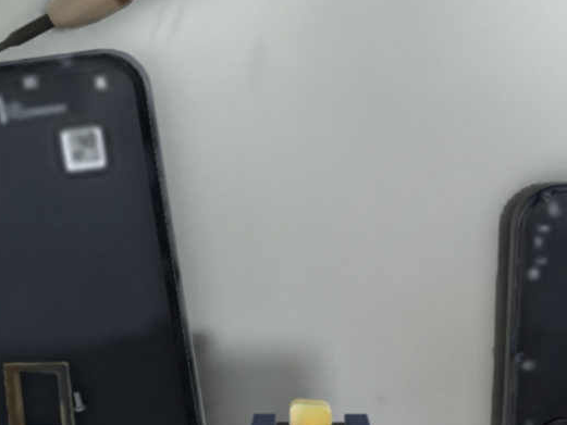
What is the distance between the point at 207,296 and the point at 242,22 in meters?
0.063

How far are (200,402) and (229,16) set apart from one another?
0.088 metres

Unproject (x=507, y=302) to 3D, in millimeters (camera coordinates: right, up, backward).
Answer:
(52, -21, -222)

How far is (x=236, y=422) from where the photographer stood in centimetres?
23.0

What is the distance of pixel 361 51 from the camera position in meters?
0.215

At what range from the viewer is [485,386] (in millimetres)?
228

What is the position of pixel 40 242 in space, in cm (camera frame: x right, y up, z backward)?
(-5.6, -0.7, -22.1)

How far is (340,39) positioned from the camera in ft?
0.703

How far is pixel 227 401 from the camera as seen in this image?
0.753 ft

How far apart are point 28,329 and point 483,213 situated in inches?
4.30

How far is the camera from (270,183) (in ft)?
0.722

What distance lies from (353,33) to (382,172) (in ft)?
0.105

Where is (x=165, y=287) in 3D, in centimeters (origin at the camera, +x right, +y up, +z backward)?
(-2.7, -1.7, -22.3)

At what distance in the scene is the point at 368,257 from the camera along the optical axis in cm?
22.3

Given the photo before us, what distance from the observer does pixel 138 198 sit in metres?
0.219

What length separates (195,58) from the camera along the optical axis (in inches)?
8.48

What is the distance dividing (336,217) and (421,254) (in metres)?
0.022
